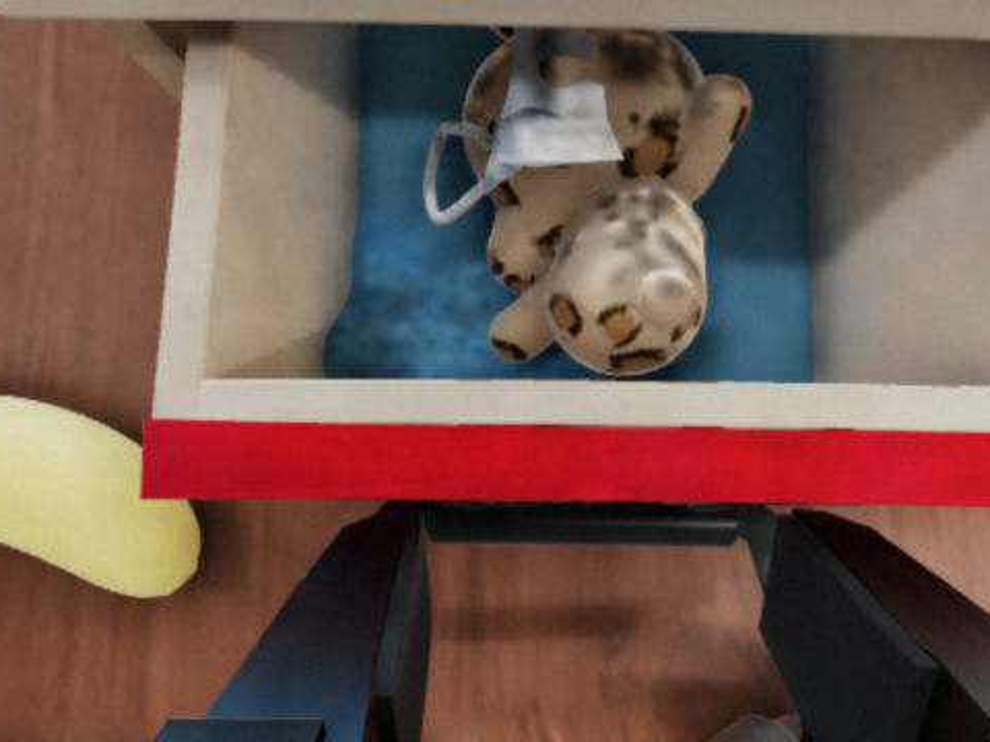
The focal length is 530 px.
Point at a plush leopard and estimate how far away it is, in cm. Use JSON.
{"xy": [640, 149], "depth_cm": 8.7}
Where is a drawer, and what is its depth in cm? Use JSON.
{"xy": [982, 235], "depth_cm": 7.3}
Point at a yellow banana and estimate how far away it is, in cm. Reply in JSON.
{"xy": [62, 508], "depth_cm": 11.7}
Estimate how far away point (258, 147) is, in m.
0.077
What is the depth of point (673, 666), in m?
0.142
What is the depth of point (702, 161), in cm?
8.8
